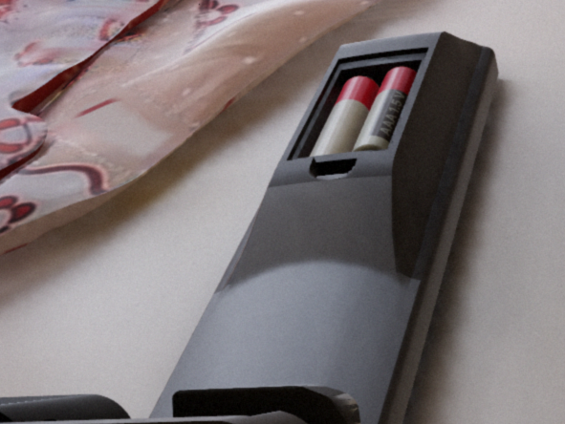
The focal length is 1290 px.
The point at 132,152 appears at a camera distance of 0.361 m.
The point at 321,313 appears at a camera distance of 0.255 m.
The point at 365,250 appears at a camera distance of 0.270 m.
The point at 472,59 appears at a camera distance of 0.347 m.
The point at 139,98 appears at a camera distance of 0.389 m.
